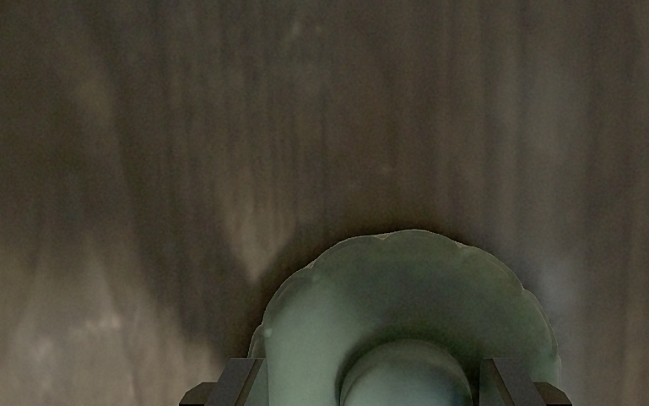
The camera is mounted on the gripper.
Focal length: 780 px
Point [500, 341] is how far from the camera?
Roughly 0.153 m
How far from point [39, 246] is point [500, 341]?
Roughly 0.101 m
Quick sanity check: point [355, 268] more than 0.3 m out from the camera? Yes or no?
No
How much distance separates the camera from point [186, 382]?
Roughly 0.176 m
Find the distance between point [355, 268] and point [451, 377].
Roughly 0.028 m
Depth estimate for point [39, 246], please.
Roughly 0.172 m
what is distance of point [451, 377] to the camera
Roughly 0.145 m
